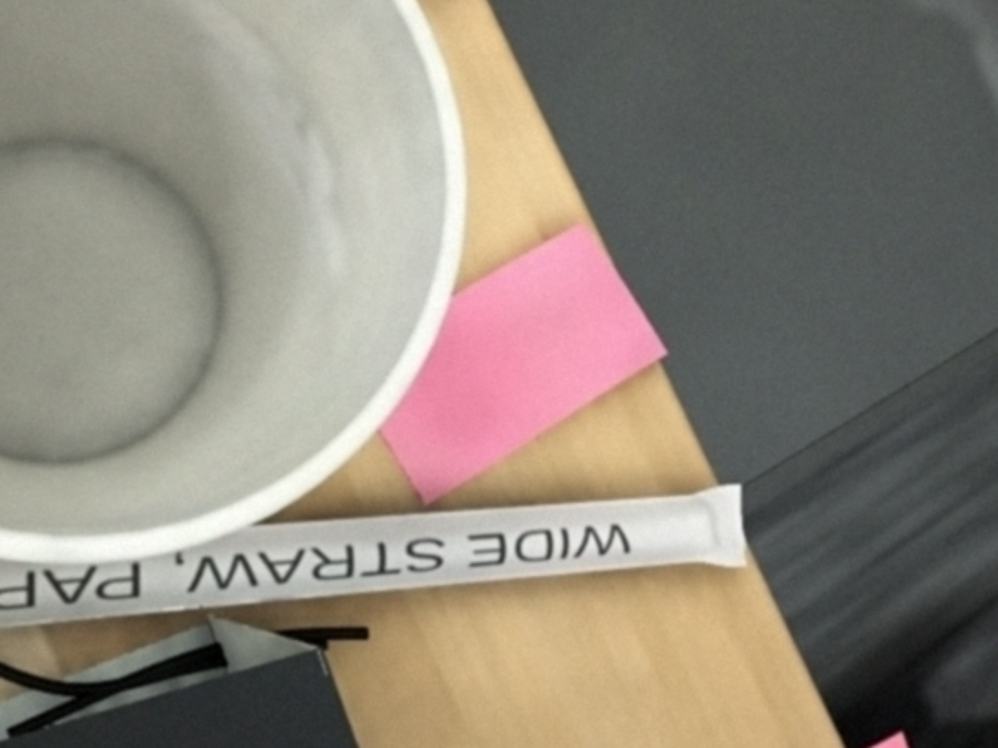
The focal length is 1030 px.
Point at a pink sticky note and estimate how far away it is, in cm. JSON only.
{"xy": [591, 324], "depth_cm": 27.7}
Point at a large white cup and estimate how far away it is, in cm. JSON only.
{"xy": [123, 317], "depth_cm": 24.1}
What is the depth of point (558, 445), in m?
0.27
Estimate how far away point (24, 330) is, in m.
0.23
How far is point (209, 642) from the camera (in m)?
0.24
